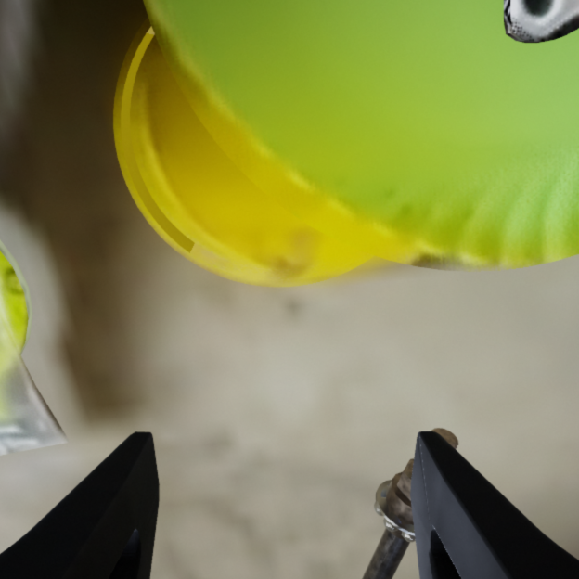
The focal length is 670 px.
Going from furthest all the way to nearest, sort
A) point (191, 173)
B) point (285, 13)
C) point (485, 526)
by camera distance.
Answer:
point (191, 173)
point (285, 13)
point (485, 526)

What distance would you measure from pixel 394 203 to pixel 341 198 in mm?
14

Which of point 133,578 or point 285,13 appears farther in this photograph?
point 285,13

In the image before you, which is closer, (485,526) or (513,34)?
(485,526)

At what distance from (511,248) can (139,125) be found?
106 mm

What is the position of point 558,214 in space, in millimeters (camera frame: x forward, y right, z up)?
(177, 71, 20)

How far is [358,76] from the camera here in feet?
0.556

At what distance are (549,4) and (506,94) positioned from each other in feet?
0.080

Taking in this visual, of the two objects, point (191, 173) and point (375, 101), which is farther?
point (191, 173)

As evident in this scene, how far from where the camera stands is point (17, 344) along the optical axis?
210 millimetres

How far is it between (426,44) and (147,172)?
0.084m

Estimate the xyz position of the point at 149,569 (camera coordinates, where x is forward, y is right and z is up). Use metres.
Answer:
(0.104, -0.022, -0.043)

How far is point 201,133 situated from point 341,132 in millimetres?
44

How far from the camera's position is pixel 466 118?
0.582 ft

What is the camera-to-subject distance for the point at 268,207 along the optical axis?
7.74 inches

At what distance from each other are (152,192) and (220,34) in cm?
5.6

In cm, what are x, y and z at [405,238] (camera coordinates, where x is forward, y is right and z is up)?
(17.3, 3.0, 1.3)

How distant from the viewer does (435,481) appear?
0.306ft

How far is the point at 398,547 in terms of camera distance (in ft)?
0.747

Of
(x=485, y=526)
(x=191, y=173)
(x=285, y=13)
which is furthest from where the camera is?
(x=191, y=173)

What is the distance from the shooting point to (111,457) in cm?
9.5

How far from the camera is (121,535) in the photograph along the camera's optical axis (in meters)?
0.087

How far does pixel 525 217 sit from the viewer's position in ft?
0.579
